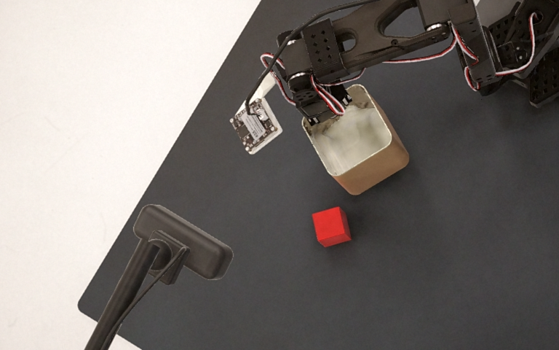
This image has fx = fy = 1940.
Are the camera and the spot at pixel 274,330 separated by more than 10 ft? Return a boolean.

false

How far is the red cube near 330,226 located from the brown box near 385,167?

0.3 ft or so.

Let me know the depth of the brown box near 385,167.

Close to 6.5 ft.

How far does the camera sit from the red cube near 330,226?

It's roughly 6.6 ft from the lens.

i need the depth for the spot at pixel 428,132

6.7 ft or so.

